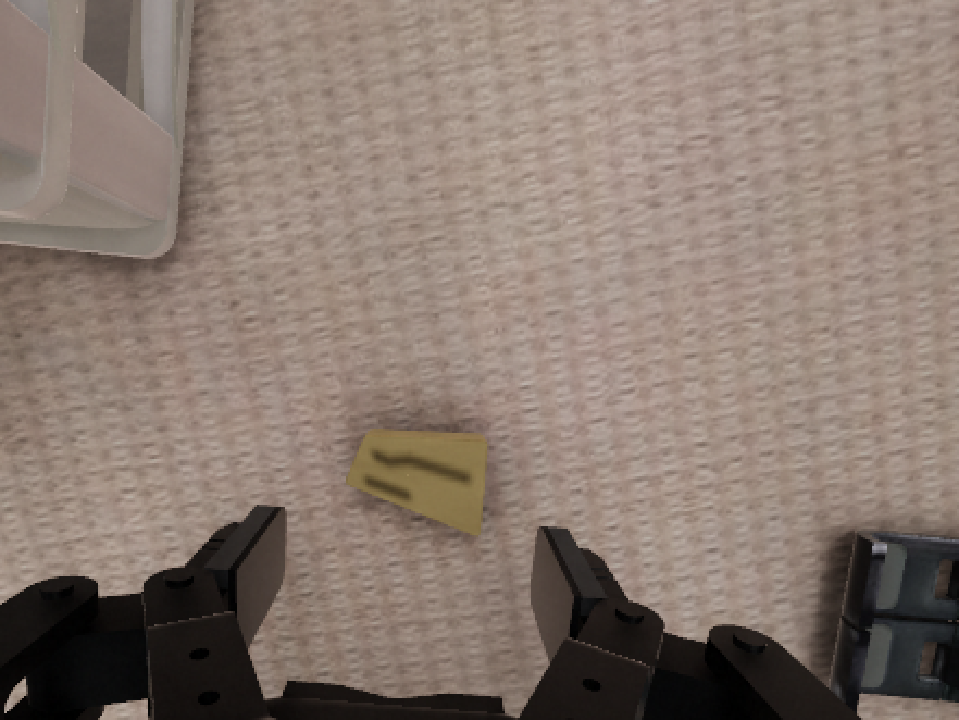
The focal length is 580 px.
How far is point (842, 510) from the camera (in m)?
0.208
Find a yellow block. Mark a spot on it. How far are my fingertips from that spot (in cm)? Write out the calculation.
Where the fingertips would meet: at (409, 552), depth ≈ 14.9 cm
Yellow block: at (403, 475), depth ≈ 19.1 cm
Forward = object depth - fingertip depth = 19.1 - 14.9 = 4.2 cm
Right of the fingertips ≈ -0.3 cm
Down from the fingertips ≈ -1.6 cm
Total distance = √(forward² + right² + down²) = √(4.2² + (-0.3)² + (-1.6)²) = 4.5 cm
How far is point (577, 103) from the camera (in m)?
0.193
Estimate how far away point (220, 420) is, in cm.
20.9
